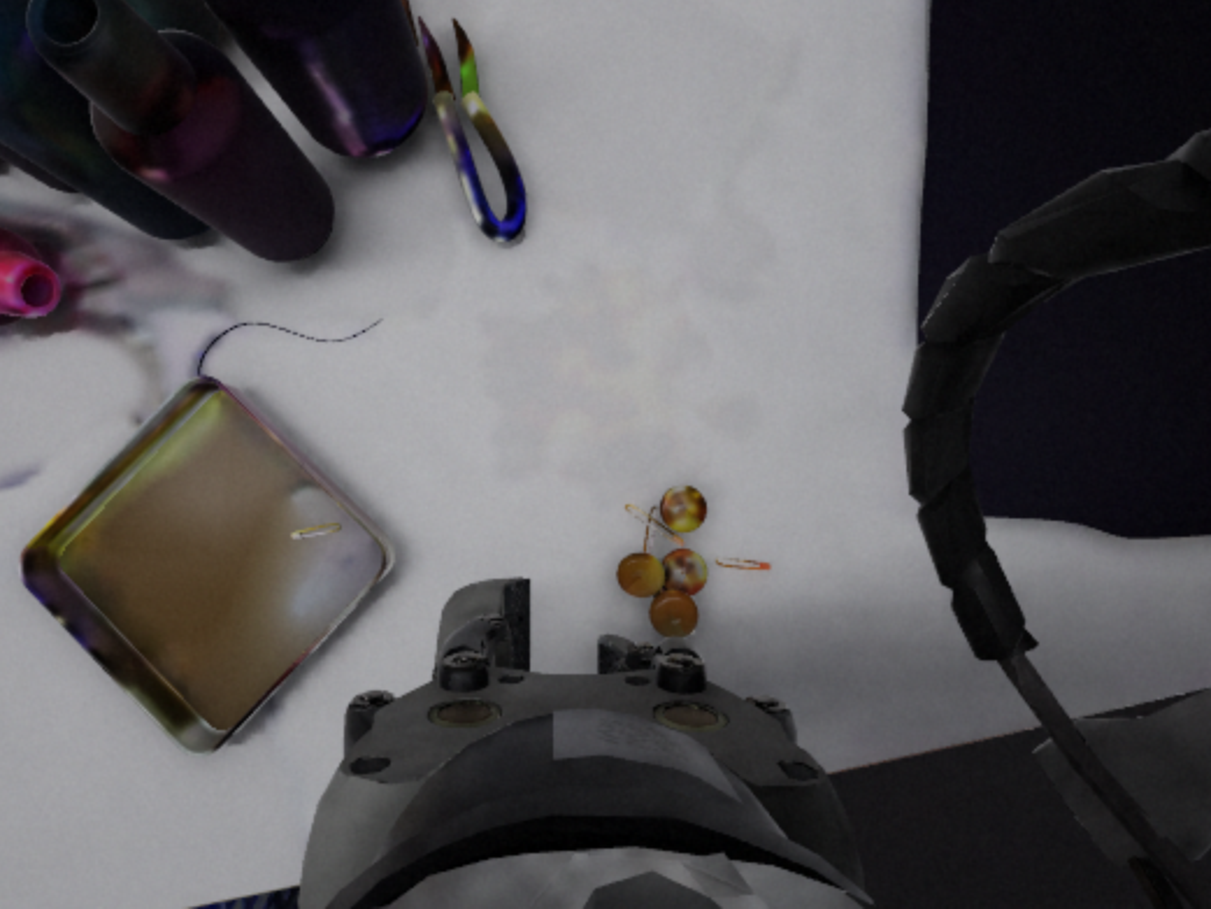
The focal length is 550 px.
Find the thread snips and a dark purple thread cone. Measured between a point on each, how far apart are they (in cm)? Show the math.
Thread snips: at (489, 126), depth: about 23.7 cm
Dark purple thread cone: at (131, 75), depth: about 14.5 cm
Difference across the image: about 9.2 cm
Depth difference = 23.7 - 14.5 = 9.2 cm
Total distance = sqrt(difference across the image^2 + depth difference^2) = sqrt(9.2^2 + 9.2^2) = 13.0 cm
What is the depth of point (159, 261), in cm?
24.8
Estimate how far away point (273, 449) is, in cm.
23.9
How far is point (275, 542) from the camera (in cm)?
23.6
